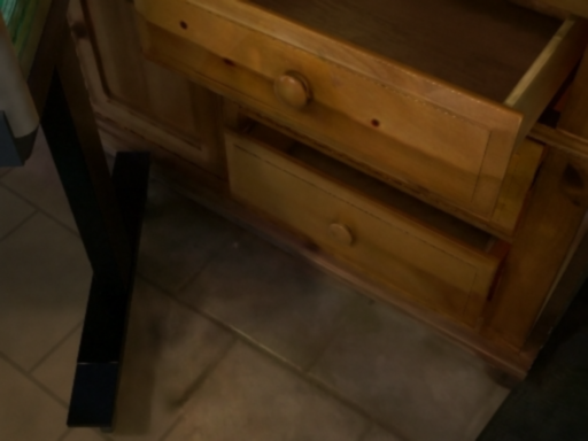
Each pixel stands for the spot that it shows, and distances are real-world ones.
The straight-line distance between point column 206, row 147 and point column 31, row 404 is 0.58 m.
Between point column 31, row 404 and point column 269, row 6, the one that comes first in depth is point column 269, row 6.
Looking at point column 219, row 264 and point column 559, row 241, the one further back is point column 219, row 264.
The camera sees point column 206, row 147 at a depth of 1.50 m.
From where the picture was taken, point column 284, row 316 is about 1.50 m away.
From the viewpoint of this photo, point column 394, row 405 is 1.38 m away.
